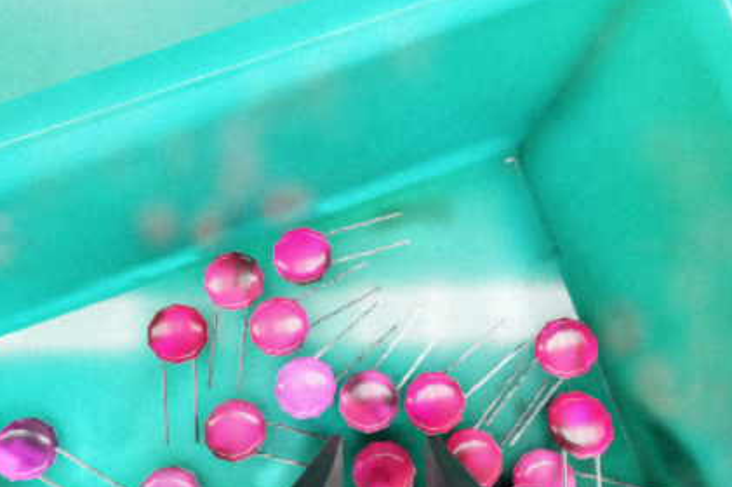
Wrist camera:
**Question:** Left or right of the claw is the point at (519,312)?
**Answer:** right

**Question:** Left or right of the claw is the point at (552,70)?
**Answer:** right

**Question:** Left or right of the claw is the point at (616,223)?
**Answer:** right

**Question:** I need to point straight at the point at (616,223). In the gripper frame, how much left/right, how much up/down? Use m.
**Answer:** right 0.06 meters, up 0.07 meters

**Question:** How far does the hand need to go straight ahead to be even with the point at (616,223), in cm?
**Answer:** roughly 1 centimeter

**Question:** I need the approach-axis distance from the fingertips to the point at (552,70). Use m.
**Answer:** roughly 0.02 meters

